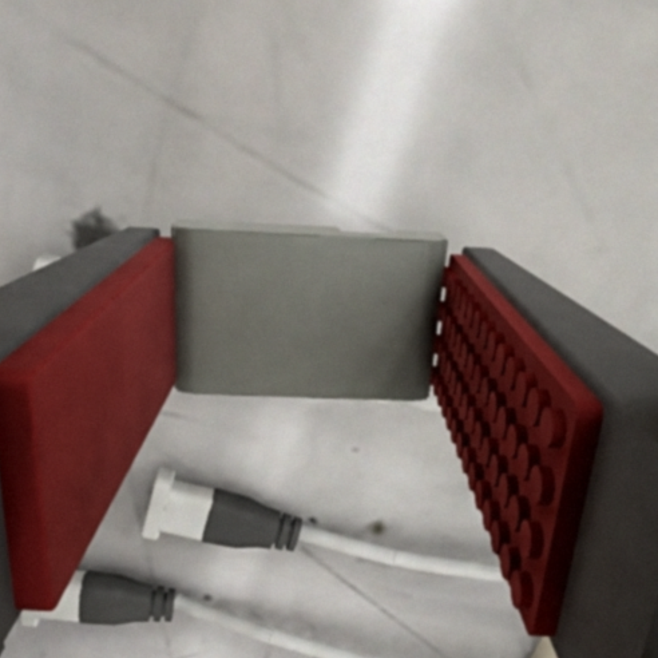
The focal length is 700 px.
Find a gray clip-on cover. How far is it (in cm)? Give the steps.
Position in the image: (262, 289)
Edges: (175, 306), (437, 316)
Apparent size = √((437 - 175)² + (316 - 306)²) = 262 px
True size ≈ 3.8 cm
Distance from the camera = focal length · true size / apparent size = 700 · 3.8 / 262 = 10.2 cm
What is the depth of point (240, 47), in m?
0.146
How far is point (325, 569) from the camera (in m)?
0.193
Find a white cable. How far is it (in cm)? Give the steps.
Position in the image: (205, 518)
Edges: (149, 501), (443, 575)
Apparent size = √((443 - 149)² + (575 - 501)²) = 303 px
True size ≈ 7.7 cm
Distance from the camera = focal length · true size / apparent size = 700 · 7.7 / 303 = 17.8 cm
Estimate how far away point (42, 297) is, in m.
0.066
